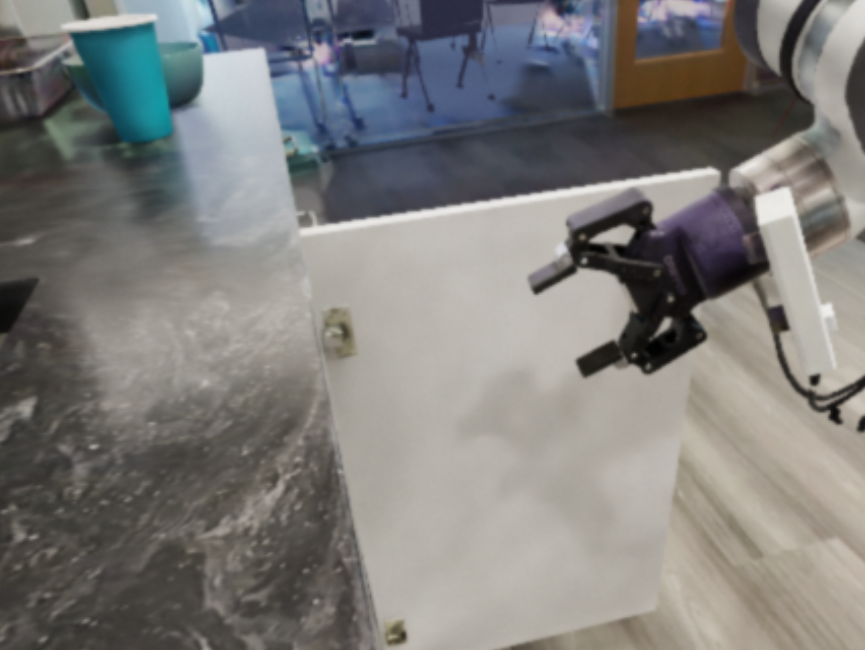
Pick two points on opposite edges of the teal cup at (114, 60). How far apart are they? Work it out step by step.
True size: about 13.8 cm
Edges: (107, 16), (127, 141)
Size in pixels = sqrt((127 - 107)^2 + (141 - 16)^2) = 127 px
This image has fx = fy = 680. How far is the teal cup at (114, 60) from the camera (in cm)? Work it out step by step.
Depth = focal length * true size / size in pixels = 680 * 13.8 / 127 = 73.9 cm
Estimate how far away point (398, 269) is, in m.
0.687
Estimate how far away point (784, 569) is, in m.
1.290
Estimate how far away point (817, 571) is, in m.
1.280
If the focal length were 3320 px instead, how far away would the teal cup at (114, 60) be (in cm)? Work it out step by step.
Depth = focal length * true size / size in pixels = 3320 * 13.8 / 127 = 360.8 cm
